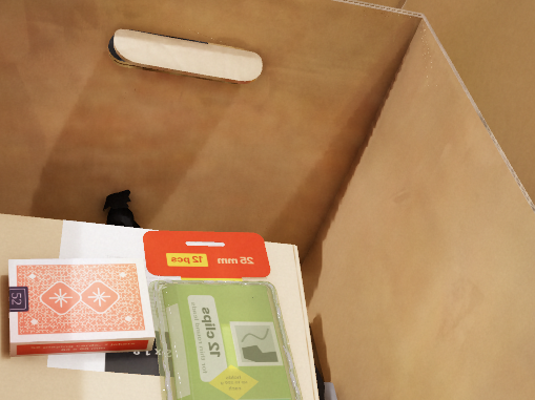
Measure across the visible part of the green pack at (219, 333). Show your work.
Actual size ≈ 9.2 cm
Edges: (155, 341), (284, 326)
Size in pixels = √((284 - 155)² + (341 - 326)²) = 130 px
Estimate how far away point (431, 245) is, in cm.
47.0
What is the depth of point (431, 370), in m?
0.456
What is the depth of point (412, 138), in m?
0.508
